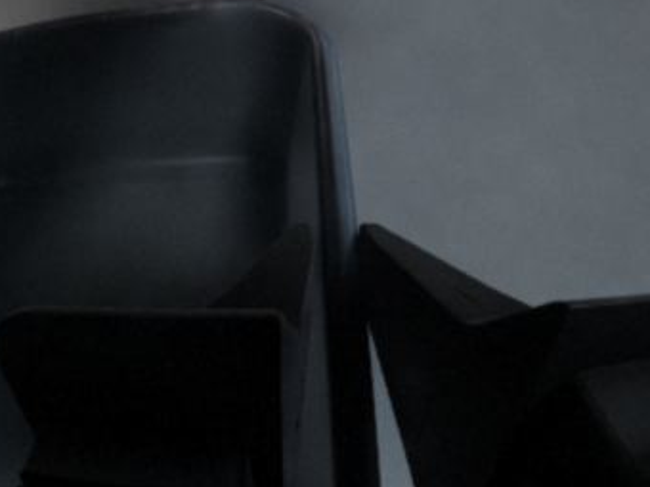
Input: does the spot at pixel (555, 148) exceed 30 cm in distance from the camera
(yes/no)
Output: No.
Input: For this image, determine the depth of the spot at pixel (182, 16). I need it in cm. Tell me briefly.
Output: Close to 16.0 cm.
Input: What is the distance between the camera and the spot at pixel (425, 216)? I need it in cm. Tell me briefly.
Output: Roughly 27.0 cm from the viewpoint.
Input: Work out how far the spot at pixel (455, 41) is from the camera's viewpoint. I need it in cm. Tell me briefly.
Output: About 16.9 cm.
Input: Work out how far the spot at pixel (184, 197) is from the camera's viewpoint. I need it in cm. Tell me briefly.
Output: About 20.8 cm from the camera.
